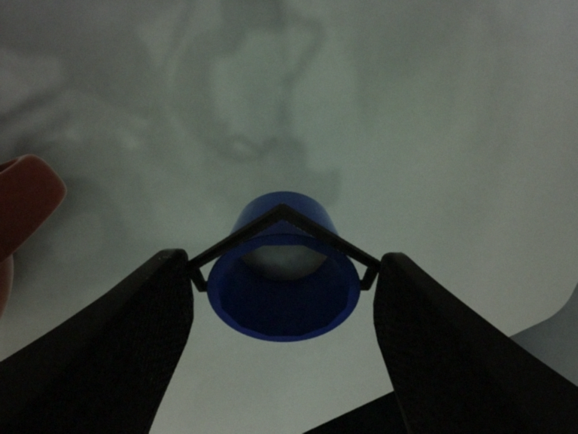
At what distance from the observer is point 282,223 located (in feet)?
0.26

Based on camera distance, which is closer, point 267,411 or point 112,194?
point 112,194

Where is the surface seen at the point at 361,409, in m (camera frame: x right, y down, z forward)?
(0.126, 0.333, 0.518)

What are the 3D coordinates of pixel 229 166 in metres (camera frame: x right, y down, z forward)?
(-0.029, -0.024, 0.146)

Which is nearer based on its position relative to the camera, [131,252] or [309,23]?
[309,23]

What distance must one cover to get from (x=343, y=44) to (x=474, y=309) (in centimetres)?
27.4

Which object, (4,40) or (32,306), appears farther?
(32,306)

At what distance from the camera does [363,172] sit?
173mm

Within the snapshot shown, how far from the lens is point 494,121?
18.8 centimetres

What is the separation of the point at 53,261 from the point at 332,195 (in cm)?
14.3

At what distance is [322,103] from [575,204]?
26.6 centimetres

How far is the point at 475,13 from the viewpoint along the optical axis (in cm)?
15.1

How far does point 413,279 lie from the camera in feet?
0.20

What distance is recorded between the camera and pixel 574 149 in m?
0.23

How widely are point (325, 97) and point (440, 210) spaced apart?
12.1 centimetres

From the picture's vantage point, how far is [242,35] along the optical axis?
0.403ft

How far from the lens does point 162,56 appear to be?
0.12m

